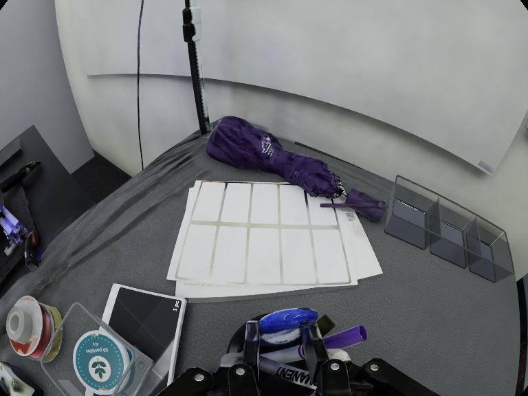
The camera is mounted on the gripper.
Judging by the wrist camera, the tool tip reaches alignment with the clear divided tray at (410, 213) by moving up.
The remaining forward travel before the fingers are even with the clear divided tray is 27.3cm.
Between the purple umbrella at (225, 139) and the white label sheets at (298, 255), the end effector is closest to the white label sheets.
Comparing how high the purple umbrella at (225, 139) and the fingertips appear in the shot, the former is higher.
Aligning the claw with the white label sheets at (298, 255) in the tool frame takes 4.0cm to the right and 2.4cm down.
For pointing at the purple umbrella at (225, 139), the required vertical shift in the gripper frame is up.
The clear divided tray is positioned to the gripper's right.
